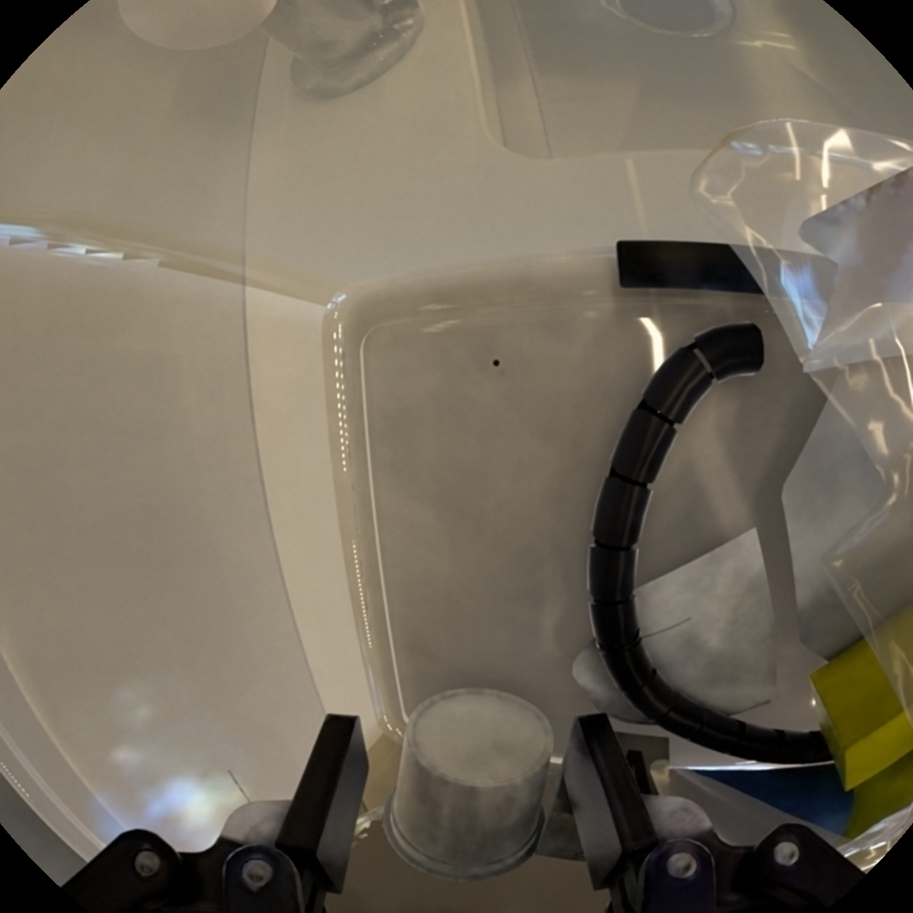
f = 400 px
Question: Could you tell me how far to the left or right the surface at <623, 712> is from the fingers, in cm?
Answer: 4.3 right

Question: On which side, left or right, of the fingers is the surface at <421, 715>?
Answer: left

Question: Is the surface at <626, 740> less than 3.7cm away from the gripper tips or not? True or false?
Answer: False.

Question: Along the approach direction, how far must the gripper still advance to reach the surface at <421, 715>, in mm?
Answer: 9

